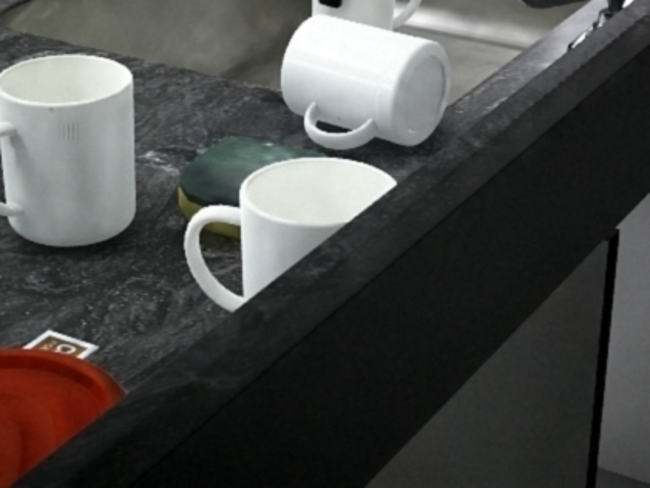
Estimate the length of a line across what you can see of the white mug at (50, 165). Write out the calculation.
True size ~ 11.2 cm
Endpoints: (50, 55), (50, 245)
Size in the image = 245 - 55 = 190 px
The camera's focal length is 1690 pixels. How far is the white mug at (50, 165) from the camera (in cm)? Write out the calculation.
Depth = focal length * true size / size in the image = 1690 * 11.2 / 190 = 99.6 cm
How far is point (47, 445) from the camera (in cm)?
69.2
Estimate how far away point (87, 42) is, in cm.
142.2
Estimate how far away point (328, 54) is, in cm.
106.8
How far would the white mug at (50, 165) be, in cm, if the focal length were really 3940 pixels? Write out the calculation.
Depth = focal length * true size / size in the image = 3940 * 11.2 / 190 = 232.3 cm
